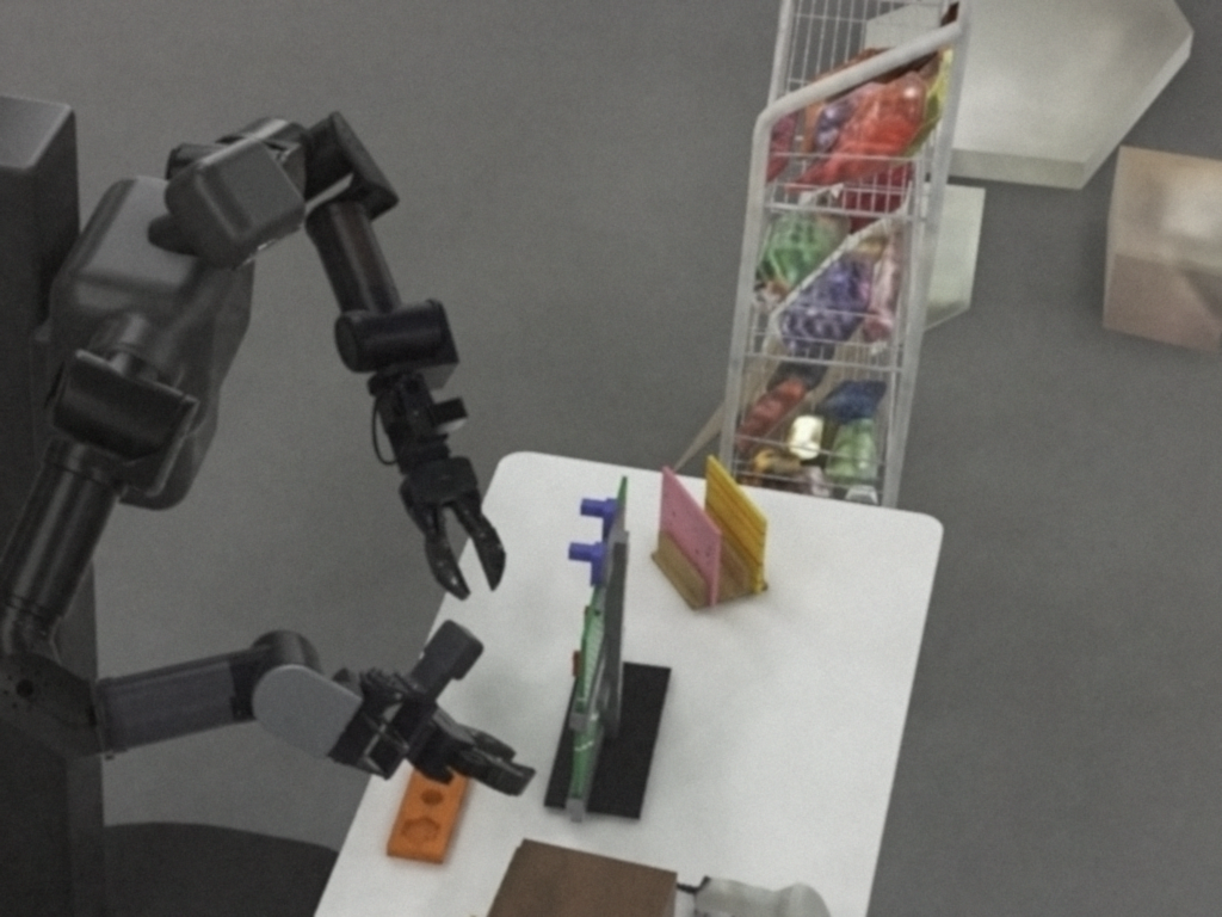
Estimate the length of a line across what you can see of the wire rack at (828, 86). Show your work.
True size ≈ 27.5 cm
Opposite edges: (744, 224), (935, 255)
Size in pixels = √((935 − 744)² + (255 − 224)²) = 193 px
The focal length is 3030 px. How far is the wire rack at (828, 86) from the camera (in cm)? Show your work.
Distance = focal length × true size ÷ size in pixels = 3030 × 27.5 ÷ 193 = 431.7 cm
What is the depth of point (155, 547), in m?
5.105
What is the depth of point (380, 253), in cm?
372.7
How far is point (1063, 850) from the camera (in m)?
4.604
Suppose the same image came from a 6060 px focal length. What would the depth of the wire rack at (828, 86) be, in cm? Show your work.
Distance = focal length × true size ÷ size in pixels = 6060 × 27.5 ÷ 193 = 863.5 cm
